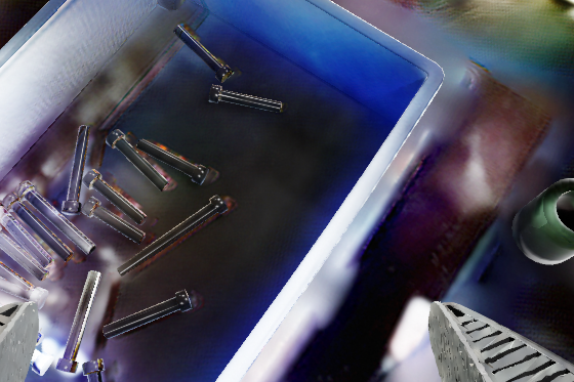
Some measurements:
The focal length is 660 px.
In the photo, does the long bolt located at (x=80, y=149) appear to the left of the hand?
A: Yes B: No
A
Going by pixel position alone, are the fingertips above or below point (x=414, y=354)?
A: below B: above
B
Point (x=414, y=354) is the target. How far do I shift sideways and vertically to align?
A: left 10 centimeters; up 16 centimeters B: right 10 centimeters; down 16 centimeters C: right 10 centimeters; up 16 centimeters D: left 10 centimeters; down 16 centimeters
B
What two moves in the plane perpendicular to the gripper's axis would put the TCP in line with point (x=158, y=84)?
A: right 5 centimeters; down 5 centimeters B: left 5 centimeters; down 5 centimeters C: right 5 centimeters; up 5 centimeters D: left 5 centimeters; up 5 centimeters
B
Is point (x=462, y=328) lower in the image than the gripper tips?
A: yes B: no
A
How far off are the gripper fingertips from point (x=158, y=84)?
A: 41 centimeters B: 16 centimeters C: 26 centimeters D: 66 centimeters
C
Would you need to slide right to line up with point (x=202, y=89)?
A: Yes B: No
B
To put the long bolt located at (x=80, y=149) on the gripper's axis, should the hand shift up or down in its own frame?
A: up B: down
B
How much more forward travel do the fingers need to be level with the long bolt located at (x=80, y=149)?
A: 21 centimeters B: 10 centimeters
A
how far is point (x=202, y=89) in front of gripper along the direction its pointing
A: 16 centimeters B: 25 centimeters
B
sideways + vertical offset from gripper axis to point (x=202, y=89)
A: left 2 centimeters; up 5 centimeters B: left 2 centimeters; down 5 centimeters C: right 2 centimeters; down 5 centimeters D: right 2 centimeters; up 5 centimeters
B
